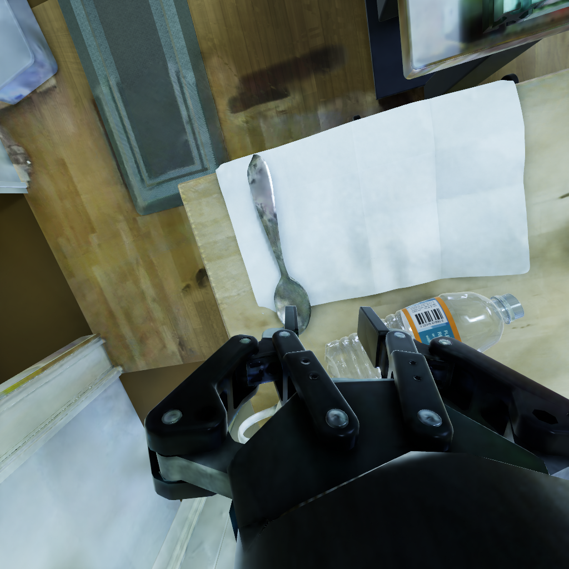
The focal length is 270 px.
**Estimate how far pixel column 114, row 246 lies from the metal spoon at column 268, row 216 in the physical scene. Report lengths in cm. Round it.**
135 centimeters

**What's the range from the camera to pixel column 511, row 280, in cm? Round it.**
28 centimeters

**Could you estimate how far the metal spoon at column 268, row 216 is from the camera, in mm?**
279 millimeters

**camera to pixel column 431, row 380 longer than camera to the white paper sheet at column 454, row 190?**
nope

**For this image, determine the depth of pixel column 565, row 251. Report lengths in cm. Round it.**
27 centimeters

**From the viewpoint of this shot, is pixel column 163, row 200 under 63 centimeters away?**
nope

